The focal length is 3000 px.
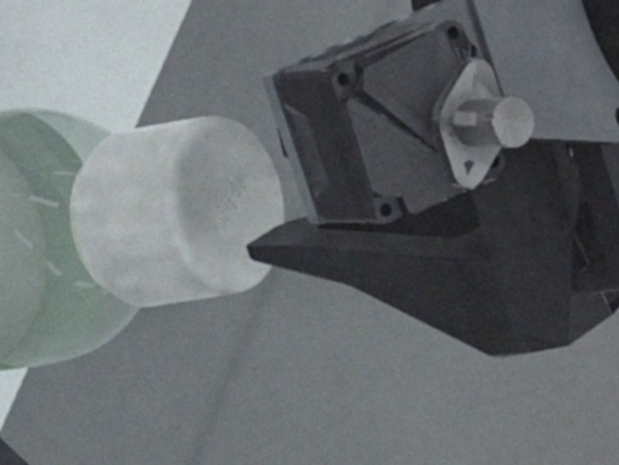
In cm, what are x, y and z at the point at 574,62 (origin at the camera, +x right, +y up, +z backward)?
(4.5, 2.9, -50.8)

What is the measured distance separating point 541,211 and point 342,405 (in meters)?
1.655

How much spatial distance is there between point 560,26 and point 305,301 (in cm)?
165.7

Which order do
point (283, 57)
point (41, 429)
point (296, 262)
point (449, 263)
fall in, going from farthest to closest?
point (283, 57)
point (41, 429)
point (296, 262)
point (449, 263)

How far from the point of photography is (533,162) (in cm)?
52.8

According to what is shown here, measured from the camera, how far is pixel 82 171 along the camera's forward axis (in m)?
0.635

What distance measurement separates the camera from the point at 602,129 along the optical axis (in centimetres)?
51.2

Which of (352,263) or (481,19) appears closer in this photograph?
(481,19)

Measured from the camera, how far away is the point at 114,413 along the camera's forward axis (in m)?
1.989

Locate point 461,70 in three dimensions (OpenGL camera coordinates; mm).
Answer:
(23, 25, -458)

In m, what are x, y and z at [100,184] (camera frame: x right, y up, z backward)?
(-0.044, 0.010, -0.630)

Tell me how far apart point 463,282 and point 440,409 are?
1.737 m

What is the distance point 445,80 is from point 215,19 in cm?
166.7

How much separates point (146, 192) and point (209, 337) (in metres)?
1.456

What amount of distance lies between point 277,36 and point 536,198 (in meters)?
1.648

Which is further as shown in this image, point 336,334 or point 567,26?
point 336,334

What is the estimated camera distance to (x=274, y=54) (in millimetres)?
2166

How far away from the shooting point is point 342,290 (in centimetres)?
219.6

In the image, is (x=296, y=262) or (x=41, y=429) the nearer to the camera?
(x=296, y=262)

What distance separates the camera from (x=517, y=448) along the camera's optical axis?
2.345 metres

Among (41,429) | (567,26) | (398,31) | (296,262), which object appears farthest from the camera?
(41,429)

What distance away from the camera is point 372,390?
2210 mm

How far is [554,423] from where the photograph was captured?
2.389m
